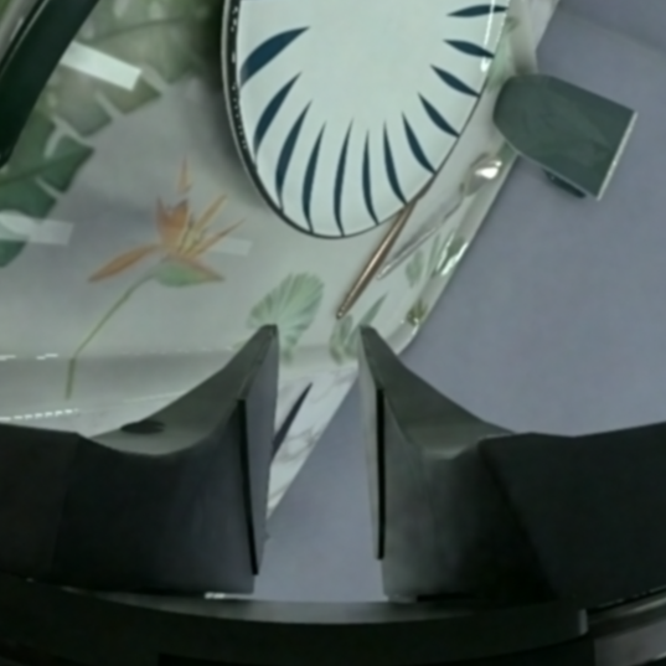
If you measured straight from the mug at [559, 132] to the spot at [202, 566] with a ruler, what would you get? 14.5 in.
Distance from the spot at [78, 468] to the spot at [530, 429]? 18.3 in.
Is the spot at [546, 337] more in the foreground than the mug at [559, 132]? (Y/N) N.
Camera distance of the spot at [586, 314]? 16.2 in.
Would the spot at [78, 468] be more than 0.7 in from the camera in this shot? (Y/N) Y.
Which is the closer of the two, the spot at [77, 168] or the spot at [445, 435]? The spot at [445, 435].
